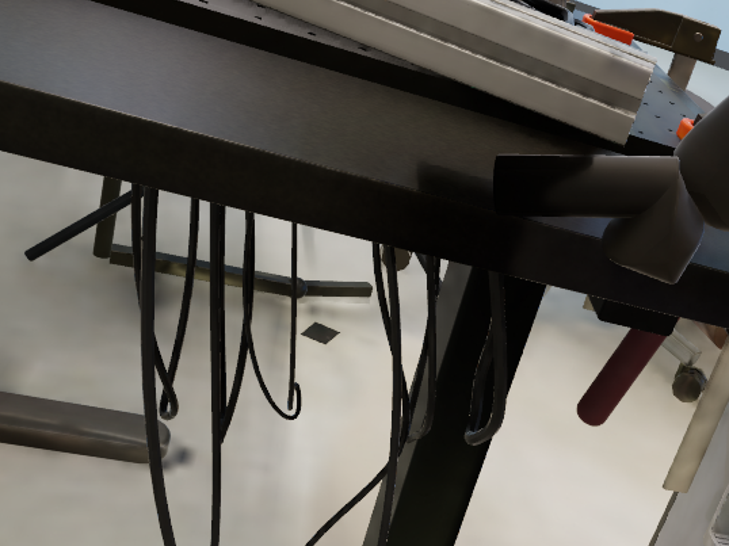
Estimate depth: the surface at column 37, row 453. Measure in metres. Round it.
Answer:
1.4 metres.
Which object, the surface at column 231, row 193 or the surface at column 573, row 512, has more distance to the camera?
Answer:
The surface at column 573, row 512.
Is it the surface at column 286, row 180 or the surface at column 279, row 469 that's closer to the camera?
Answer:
The surface at column 286, row 180.
